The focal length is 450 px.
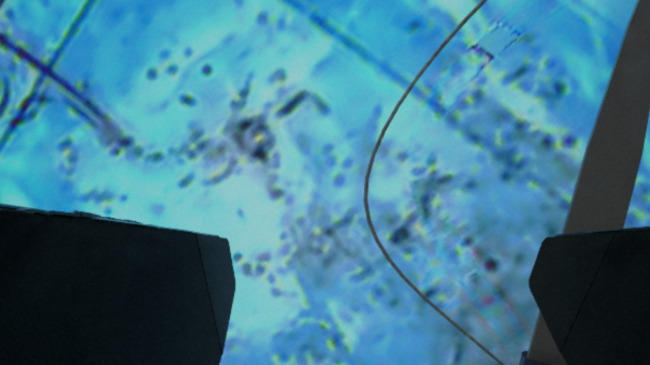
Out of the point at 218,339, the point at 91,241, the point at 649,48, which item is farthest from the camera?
the point at 649,48

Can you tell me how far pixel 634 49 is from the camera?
131mm

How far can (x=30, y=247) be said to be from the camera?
1.13 inches

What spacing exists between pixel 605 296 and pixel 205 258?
2.15 inches

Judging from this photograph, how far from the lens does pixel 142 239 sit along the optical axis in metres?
0.044

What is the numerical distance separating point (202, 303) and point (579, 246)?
0.180 feet

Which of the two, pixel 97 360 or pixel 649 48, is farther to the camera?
pixel 649 48

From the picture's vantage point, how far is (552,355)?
14.3 cm

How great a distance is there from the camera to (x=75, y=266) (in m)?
0.033

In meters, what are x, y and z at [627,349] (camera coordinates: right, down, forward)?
(0.038, 0.021, 0.056)

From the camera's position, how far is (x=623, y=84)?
13.2 centimetres

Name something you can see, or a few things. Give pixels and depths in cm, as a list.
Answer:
- knife (622, 134): 13.4 cm

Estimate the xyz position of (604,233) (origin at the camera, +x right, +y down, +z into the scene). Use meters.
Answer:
(0.038, 0.007, 0.060)

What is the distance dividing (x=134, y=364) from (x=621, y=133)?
14.3 centimetres

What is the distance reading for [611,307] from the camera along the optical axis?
59 mm

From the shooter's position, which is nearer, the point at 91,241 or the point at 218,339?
the point at 91,241

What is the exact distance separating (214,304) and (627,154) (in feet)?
0.423

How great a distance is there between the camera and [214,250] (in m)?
0.068
